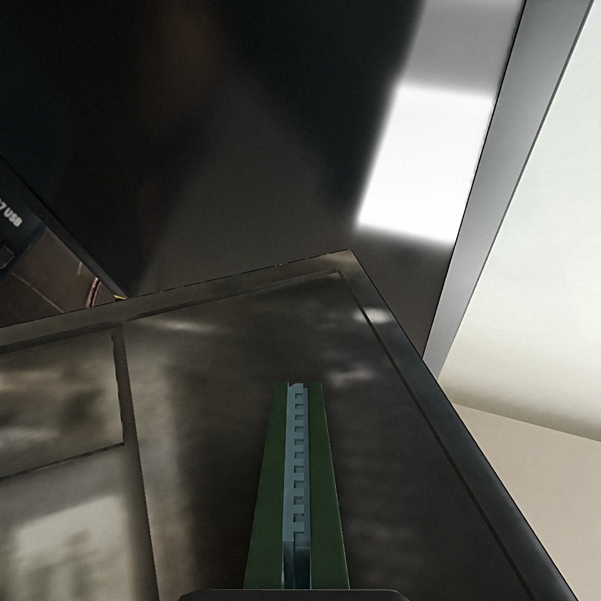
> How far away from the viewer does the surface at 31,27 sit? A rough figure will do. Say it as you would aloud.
twenty-one centimetres
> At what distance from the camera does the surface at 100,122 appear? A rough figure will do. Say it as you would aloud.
twenty-five centimetres
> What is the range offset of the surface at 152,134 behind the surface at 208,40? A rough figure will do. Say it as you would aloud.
six centimetres
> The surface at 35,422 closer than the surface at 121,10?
yes
